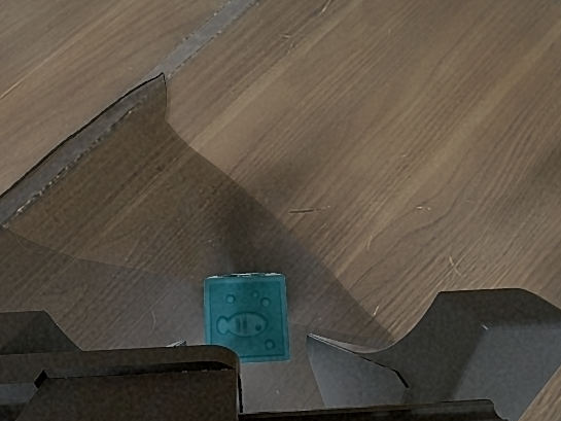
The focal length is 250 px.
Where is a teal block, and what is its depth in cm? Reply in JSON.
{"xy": [259, 301], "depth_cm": 16.2}
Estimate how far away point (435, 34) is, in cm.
26.0
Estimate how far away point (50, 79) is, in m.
0.245
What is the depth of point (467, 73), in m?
0.254
